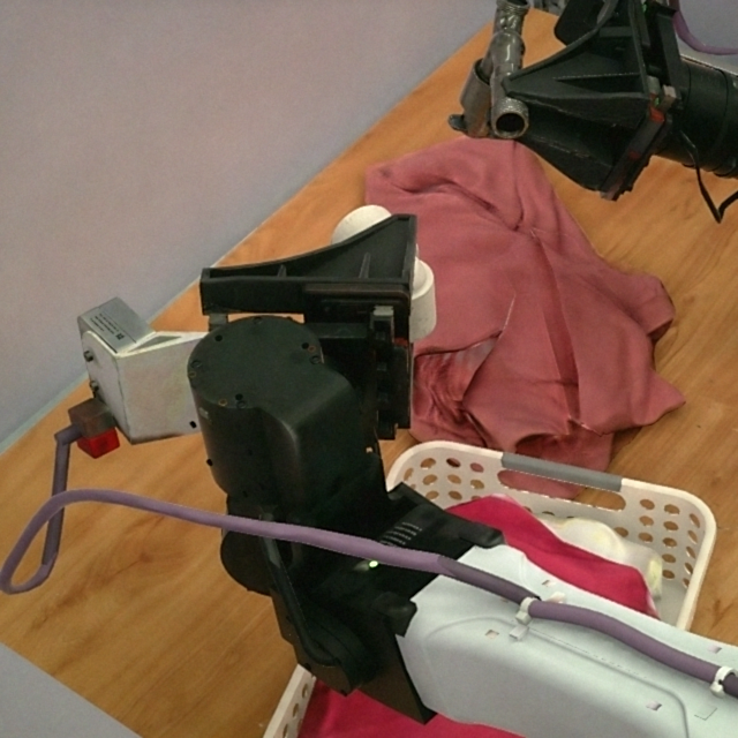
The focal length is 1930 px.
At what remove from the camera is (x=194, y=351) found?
81.3cm

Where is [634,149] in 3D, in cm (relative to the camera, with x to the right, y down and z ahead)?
(14.8, -12.2, 107.6)

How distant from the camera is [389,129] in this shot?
164.4cm

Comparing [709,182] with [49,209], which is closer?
[49,209]

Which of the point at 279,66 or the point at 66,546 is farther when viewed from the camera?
the point at 279,66

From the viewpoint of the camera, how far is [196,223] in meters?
1.534

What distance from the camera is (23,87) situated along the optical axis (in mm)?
1318

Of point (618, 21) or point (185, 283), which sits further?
point (185, 283)

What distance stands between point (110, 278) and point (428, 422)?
0.926 ft

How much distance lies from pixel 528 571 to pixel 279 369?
132mm

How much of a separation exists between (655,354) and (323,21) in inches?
15.46

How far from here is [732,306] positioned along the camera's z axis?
4.766ft

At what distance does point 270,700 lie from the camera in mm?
1233

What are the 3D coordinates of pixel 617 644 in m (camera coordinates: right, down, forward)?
(0.092, 0.102, 0.714)

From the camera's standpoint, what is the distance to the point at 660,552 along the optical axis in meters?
1.253

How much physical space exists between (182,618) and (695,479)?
36.4 cm

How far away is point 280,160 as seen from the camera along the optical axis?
1592 millimetres
